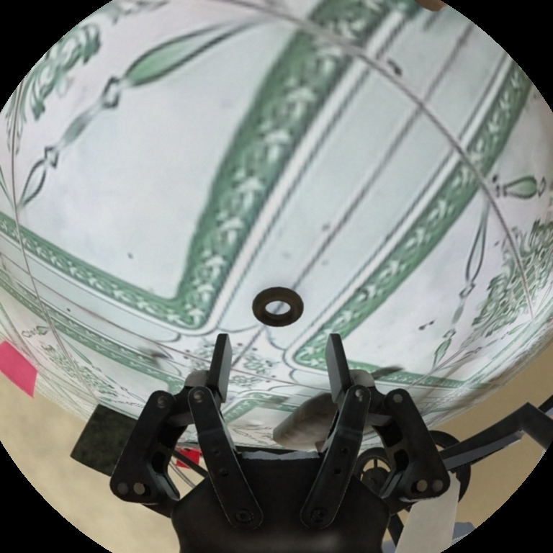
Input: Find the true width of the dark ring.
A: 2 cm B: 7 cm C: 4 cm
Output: C
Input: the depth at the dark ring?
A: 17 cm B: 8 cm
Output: A
